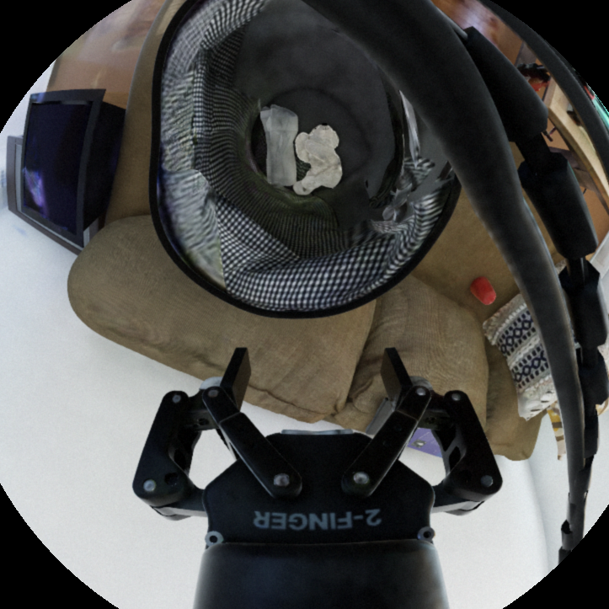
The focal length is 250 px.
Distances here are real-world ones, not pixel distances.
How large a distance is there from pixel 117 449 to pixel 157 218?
19.93 inches

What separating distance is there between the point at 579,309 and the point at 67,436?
712 mm

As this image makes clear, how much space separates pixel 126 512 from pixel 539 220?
134.5 centimetres

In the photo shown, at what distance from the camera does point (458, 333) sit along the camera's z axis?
0.60m

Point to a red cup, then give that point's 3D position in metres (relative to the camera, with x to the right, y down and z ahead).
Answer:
[485, 287], at (0.582, -0.057, 0.641)

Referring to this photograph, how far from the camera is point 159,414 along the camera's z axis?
0.09 meters

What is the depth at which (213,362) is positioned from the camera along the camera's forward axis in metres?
0.44

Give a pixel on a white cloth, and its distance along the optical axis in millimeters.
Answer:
[279, 157], 499 millimeters

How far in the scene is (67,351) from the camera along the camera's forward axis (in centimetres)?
44.0

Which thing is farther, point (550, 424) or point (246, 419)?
point (550, 424)

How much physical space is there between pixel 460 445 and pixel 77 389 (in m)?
0.72

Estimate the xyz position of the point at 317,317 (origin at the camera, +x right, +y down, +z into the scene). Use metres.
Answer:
(0.016, 0.015, 0.291)

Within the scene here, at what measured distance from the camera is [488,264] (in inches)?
25.53

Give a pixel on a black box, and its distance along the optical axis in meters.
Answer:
(113,117), 0.297 meters

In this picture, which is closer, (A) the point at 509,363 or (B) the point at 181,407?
(B) the point at 181,407

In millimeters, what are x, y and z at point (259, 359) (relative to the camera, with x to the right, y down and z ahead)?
(-81, 99, 433)

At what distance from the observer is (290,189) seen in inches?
23.17

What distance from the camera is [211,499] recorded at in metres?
0.06

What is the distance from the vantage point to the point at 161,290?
390mm
